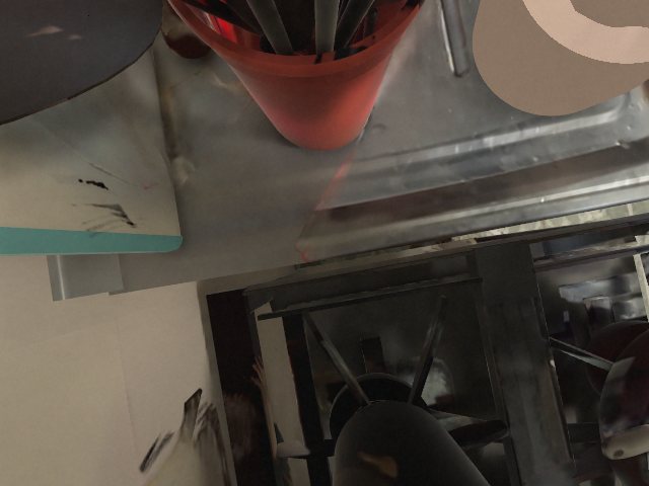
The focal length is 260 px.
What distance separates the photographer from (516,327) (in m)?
0.303

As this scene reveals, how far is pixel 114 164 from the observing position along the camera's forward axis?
17.0 centimetres

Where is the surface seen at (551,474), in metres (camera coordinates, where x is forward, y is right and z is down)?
(0.298, 0.258, 0.264)

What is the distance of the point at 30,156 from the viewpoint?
0.423ft

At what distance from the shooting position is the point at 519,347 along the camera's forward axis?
0.992 ft

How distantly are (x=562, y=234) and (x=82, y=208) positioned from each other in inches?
17.35

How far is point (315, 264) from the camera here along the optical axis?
3.704 ft

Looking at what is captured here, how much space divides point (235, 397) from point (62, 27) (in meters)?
0.353

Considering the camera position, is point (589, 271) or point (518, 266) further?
point (589, 271)

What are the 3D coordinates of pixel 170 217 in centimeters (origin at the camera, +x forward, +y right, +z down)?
(20.8, -12.2, -2.1)

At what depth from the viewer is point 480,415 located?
0.408 m

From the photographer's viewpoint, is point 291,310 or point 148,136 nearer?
point 148,136

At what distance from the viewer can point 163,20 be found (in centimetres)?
19.2

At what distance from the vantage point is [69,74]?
0.052 m

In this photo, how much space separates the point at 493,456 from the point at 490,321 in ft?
0.880

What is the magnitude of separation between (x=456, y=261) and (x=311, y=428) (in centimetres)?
32.3

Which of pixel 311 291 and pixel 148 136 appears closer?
pixel 148 136
